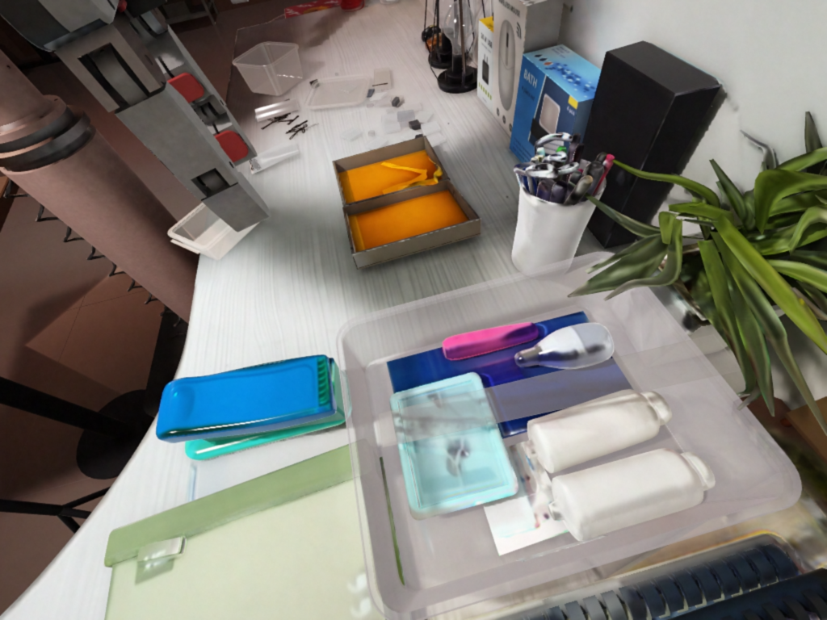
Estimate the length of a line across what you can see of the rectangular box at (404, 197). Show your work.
Physical size ≈ 17.9 cm
Edges: (344, 215), (453, 184)
Apparent size = sqrt((453 - 344)^2 + (215 - 184)^2) = 113 px
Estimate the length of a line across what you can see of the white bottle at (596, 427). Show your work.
Physical size ≈ 13.4 cm
Edges: (524, 452), (668, 404)
Apparent size = sqrt((668 - 524)^2 + (452 - 404)^2) = 152 px
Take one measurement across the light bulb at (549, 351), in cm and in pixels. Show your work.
Physical size ≈ 9.3 cm
Edges: (515, 360), (611, 337)
Apparent size = sqrt((611 - 515)^2 + (360 - 337)^2) = 99 px
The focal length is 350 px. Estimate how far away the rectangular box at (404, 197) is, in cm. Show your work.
Distance from the camera = focal length * physical size / apparent size = 350 * 17.9 / 113 = 55.4 cm
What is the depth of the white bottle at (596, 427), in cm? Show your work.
Distance from the camera = focal length * physical size / apparent size = 350 * 13.4 / 152 = 30.9 cm
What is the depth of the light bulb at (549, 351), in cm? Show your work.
Distance from the camera = focal length * physical size / apparent size = 350 * 9.3 / 99 = 32.9 cm
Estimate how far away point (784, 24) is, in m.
0.266
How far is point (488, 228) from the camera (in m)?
0.513
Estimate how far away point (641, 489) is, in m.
0.269
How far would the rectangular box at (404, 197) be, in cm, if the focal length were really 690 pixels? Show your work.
Distance from the camera = focal length * physical size / apparent size = 690 * 17.9 / 113 = 109.3 cm
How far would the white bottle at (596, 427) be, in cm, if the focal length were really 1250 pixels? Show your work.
Distance from the camera = focal length * physical size / apparent size = 1250 * 13.4 / 152 = 110.2 cm
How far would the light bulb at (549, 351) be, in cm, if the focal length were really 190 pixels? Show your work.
Distance from the camera = focal length * physical size / apparent size = 190 * 9.3 / 99 = 17.8 cm
